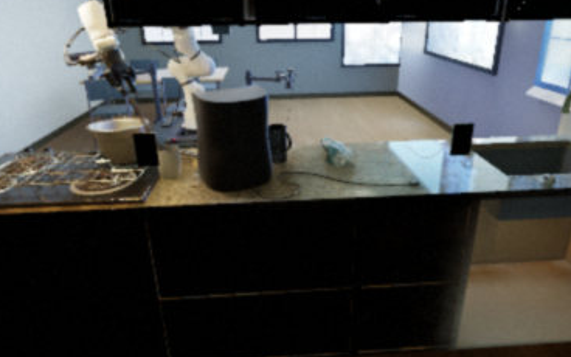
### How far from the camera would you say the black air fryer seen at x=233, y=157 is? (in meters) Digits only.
1.44

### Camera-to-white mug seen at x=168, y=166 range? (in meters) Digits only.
1.60

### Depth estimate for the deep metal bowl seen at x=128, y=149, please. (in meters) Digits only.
1.67

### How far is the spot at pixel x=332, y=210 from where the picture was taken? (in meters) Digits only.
1.47

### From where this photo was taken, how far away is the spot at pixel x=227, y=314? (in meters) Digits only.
1.65

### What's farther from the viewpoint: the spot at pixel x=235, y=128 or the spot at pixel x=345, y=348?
spot at pixel x=345, y=348

